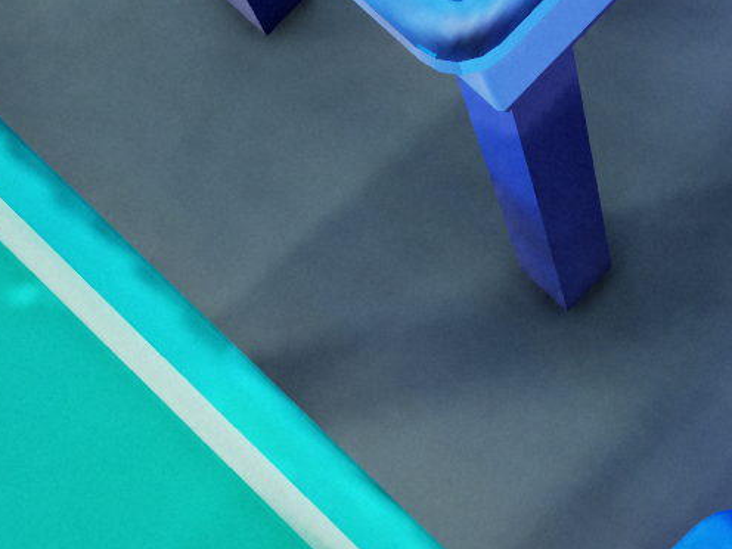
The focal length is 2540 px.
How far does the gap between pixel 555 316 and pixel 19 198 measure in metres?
0.55

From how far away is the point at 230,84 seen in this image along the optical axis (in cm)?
123.4

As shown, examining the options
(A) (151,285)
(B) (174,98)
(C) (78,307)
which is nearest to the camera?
(A) (151,285)

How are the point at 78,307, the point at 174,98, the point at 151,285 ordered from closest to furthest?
the point at 151,285 < the point at 78,307 < the point at 174,98

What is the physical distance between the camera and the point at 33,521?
79.1cm

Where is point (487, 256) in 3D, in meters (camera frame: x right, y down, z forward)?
(0.058, -0.009, 1.198)

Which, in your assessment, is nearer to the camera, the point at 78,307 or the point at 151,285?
the point at 151,285

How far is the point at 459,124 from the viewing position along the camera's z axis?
1214mm

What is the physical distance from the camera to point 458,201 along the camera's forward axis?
120.6 centimetres

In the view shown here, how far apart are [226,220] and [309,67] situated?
85 mm

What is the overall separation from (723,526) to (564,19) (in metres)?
0.20

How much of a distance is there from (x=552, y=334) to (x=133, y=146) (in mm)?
225

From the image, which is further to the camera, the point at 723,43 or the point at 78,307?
the point at 723,43

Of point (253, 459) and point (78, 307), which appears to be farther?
point (78, 307)

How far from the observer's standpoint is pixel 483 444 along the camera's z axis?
1179 millimetres

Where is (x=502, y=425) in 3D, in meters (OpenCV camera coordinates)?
(0.064, 0.070, 1.180)

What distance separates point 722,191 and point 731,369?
3.36 inches

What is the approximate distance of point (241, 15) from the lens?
124.1 centimetres

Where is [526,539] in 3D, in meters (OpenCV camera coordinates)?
(0.074, 0.122, 1.167)

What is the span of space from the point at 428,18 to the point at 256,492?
18.3 cm

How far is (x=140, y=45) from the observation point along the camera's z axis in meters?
1.25

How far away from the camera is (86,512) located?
79.0cm

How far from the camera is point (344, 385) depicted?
1.19m
